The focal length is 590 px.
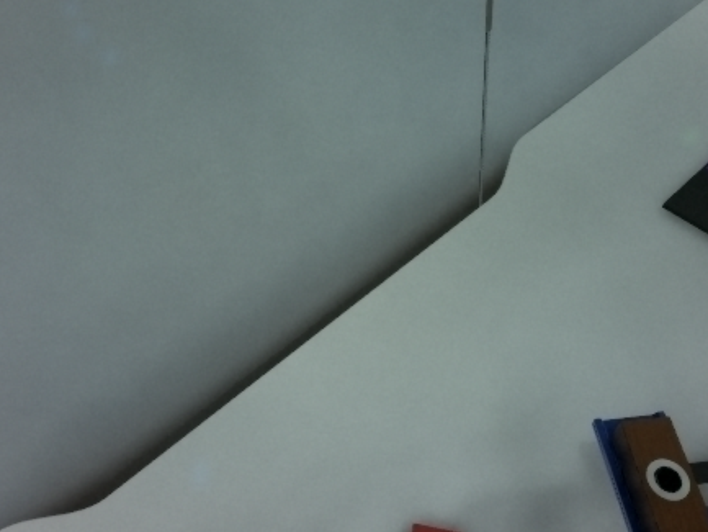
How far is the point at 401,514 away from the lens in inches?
12.23

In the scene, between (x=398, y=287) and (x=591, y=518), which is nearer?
(x=591, y=518)

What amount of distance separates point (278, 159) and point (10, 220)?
0.403ft

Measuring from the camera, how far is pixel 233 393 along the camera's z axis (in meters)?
0.407

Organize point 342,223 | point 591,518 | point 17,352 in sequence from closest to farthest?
point 17,352
point 591,518
point 342,223

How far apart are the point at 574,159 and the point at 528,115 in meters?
0.045

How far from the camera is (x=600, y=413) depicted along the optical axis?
12.81 inches

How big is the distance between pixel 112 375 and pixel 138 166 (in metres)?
0.131

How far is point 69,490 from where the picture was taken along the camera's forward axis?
360mm

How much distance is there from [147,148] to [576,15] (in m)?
0.298

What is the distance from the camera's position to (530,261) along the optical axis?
379 mm

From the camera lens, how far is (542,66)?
0.396 meters

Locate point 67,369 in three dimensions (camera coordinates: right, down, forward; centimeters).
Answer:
(-14.3, 5.0, 29.3)

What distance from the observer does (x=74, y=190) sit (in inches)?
9.04

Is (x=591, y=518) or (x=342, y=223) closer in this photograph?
(x=591, y=518)

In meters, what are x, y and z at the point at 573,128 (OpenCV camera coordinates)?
(0.161, -0.103, 0.434)

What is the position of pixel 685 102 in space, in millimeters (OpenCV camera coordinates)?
(242, -122, 434)

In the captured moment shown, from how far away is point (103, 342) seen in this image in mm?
297

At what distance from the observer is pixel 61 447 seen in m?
0.329

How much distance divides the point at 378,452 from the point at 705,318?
19.8 centimetres

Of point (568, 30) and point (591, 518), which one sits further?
point (568, 30)

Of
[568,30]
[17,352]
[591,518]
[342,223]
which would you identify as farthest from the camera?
[568,30]

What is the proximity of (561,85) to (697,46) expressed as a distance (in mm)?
130
